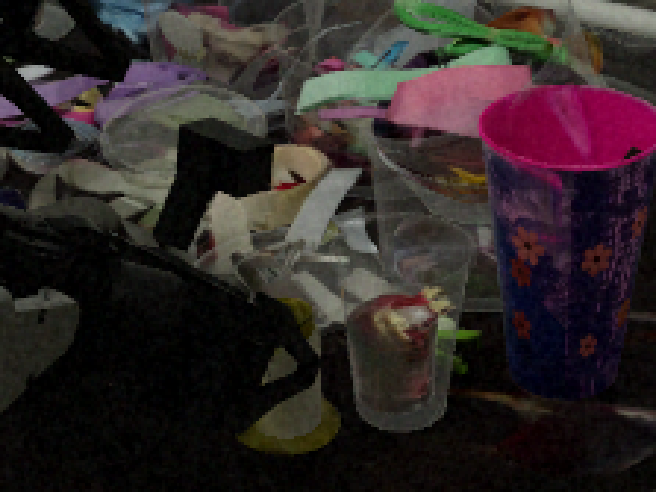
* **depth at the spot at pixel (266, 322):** 98.7 cm.
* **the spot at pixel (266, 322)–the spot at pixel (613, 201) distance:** 19.2 cm.
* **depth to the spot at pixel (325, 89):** 118.9 cm.
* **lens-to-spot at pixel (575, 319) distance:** 108.2 cm.
